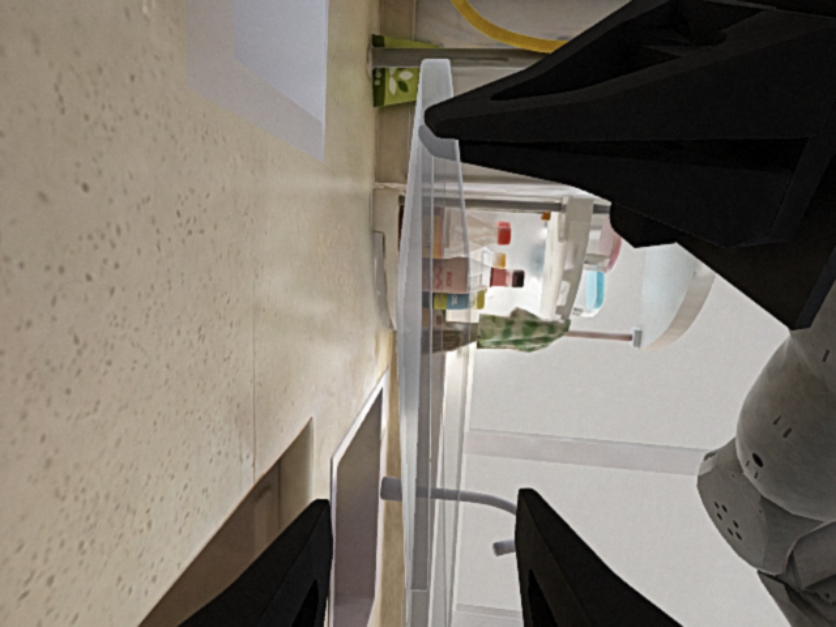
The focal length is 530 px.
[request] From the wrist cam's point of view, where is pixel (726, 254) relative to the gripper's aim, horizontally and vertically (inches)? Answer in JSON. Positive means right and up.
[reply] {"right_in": 3.7, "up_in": 1.3}
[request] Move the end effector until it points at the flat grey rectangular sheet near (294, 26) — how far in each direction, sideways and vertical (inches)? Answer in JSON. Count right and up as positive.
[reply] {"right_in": -4.3, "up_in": 4.7}
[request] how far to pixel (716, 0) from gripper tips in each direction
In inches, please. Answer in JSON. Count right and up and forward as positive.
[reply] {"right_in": 2.7, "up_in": 3.9, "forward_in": 2.6}
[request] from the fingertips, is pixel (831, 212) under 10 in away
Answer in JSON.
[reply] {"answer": true}
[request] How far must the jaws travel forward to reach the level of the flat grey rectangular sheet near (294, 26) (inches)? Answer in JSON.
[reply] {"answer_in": 15.6}
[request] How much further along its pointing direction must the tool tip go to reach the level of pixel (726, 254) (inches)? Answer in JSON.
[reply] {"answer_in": 3.0}
